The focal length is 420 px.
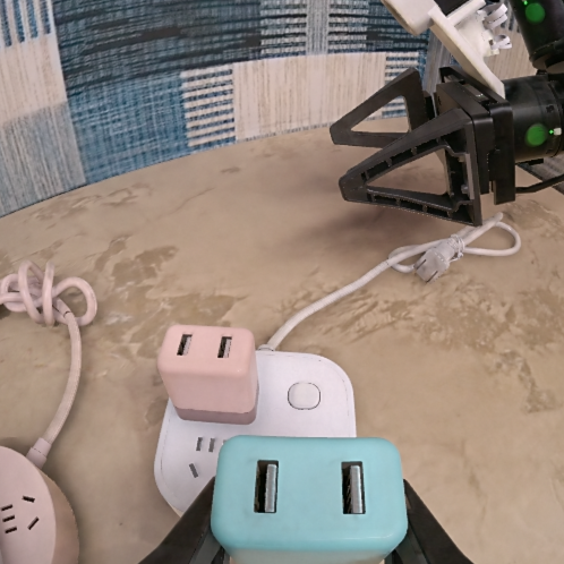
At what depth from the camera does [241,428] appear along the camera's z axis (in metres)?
0.196

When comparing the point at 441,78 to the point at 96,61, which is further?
the point at 96,61

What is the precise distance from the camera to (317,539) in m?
0.071

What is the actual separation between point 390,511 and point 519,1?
0.309 m

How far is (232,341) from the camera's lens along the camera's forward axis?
0.586ft

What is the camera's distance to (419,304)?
0.302 metres

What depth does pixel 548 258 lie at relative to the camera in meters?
0.347

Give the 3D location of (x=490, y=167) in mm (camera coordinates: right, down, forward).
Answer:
(115, -66, 207)

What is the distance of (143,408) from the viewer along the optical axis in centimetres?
23.8

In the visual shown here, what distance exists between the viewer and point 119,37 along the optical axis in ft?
1.323

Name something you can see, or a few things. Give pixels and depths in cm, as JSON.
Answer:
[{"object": "pink plug", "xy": [215, 390], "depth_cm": 17.6}, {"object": "white bundled cord", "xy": [426, 265], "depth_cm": 31.1}, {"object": "blue plug", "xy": [324, 512], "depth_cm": 7.4}, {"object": "power strip cord", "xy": [47, 436], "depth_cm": 20.3}, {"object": "white power cord", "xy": [304, 313], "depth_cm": 27.8}, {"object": "pink round power strip", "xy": [39, 549], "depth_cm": 14.4}]

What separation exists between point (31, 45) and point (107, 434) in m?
0.411

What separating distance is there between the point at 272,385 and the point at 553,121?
228 millimetres

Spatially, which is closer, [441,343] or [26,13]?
[441,343]

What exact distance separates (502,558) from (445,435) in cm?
8.1

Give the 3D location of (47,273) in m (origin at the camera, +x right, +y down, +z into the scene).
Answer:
(-0.168, -0.008, 0.269)

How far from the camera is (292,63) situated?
527 mm

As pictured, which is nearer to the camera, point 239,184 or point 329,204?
point 329,204
